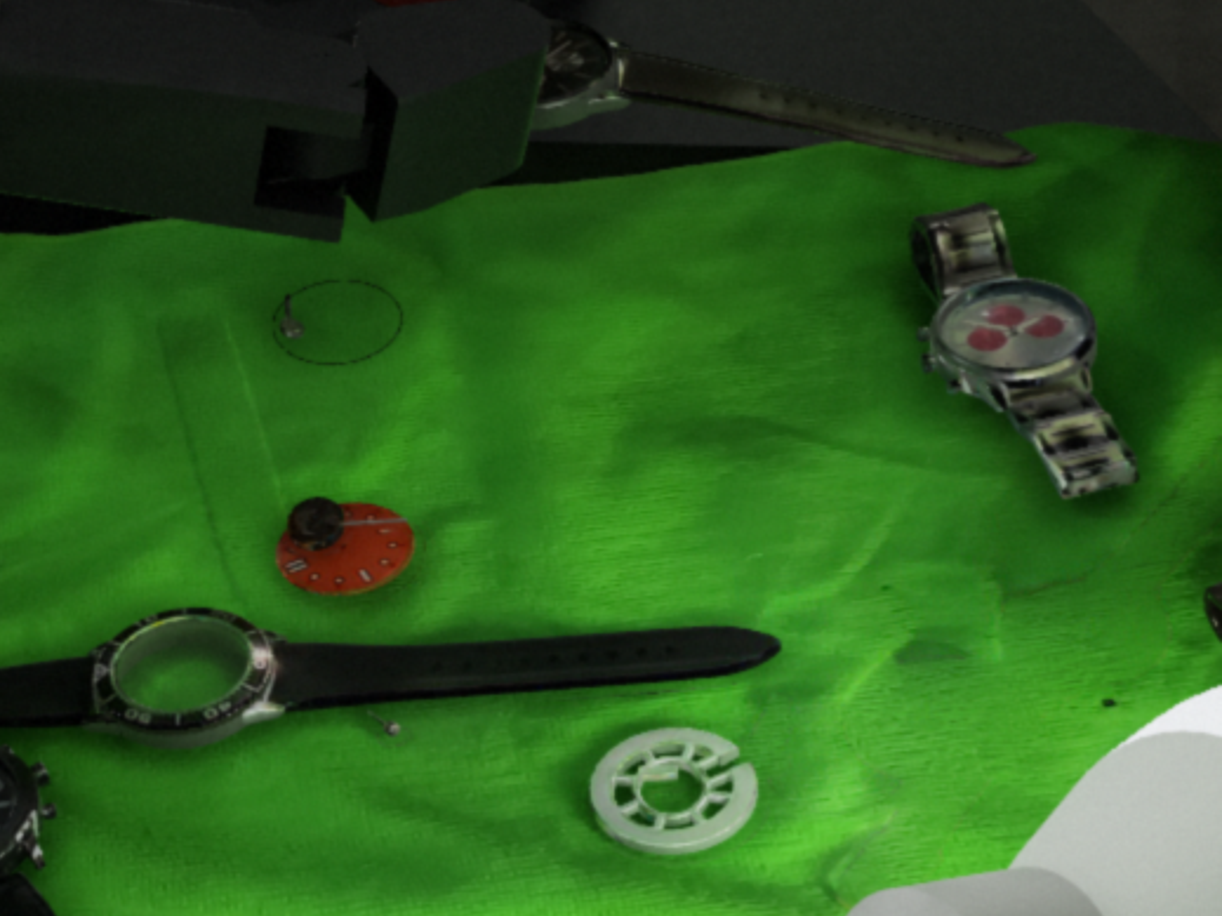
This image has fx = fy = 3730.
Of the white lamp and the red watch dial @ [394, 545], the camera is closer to the white lamp.
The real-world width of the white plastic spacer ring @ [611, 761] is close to 4 centimetres.
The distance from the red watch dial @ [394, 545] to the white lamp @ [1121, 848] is 31 centimetres.
